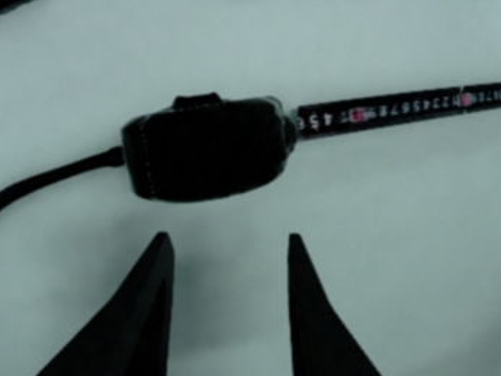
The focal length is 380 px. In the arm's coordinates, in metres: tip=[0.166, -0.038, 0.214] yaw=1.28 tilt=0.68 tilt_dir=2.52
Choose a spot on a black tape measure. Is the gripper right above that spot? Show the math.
Black tape measure: at (180, 153)
Spot straight below the gripper: (197, 176)
Gap right in the picture ≈ -0.013 m
Gap up in the picture ≈ 0.025 m
Picture right, in the arm's axes = (cos(yaw), sin(yaw)) = (cos(1.28), sin(1.28)) = (0.287, 0.958)
Picture up, in the arm's axes = (-sin(yaw), cos(yaw)) = (-0.958, 0.287)
Move = gap right × picture right + gap up × picture up = -0.013 × (0.287, 0.958) + 0.025 × (-0.958, 0.287) = (-0.028, -0.005) m
Goal = tip + move = (0.166, -0.038) + (-0.028, -0.005) = (0.138, -0.043) m
Length of the move = √((-0.028)² + (-0.005)²) = 0.028 m
Lined up (within 0.02 m)? 0.028 ≥ 0.02, so no
